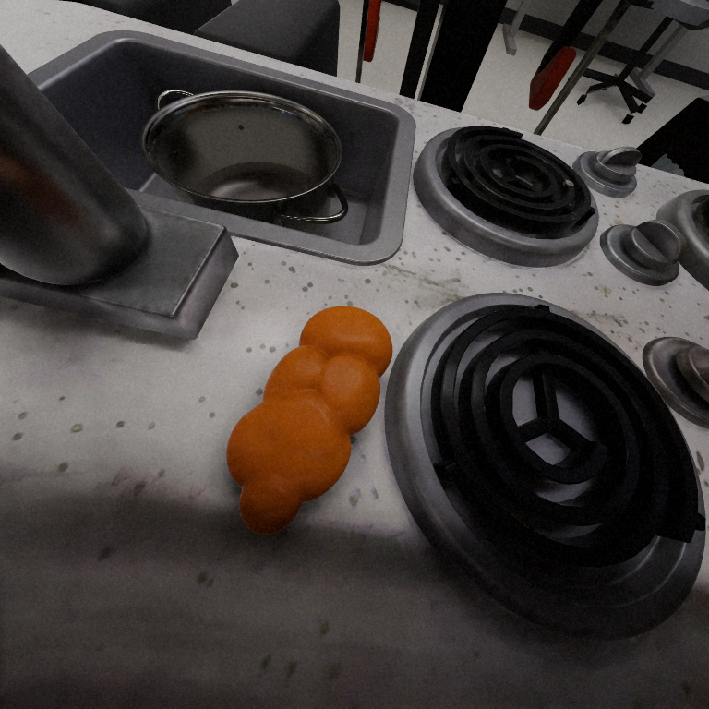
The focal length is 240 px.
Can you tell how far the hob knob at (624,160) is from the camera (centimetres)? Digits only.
19.4
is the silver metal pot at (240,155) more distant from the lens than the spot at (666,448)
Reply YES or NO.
YES
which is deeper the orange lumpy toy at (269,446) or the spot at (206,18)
spot at (206,18)
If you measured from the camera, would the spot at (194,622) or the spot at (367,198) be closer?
spot at (194,622)
